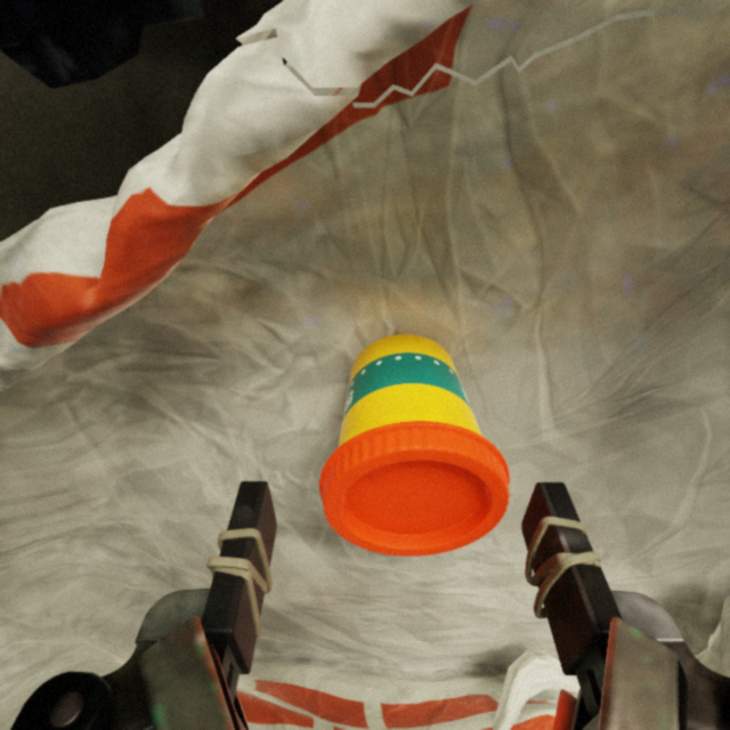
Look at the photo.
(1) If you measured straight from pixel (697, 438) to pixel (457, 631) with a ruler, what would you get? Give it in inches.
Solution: ~7.9 inches
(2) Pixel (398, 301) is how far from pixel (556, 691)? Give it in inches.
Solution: ~11.1 inches
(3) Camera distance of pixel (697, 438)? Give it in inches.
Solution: ~7.2 inches
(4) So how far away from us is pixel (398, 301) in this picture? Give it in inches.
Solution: ~5.7 inches
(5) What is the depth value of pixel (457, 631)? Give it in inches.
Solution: ~11.8 inches
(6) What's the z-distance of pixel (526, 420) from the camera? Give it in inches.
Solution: ~7.0 inches
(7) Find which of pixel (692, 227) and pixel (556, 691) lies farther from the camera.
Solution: pixel (556, 691)
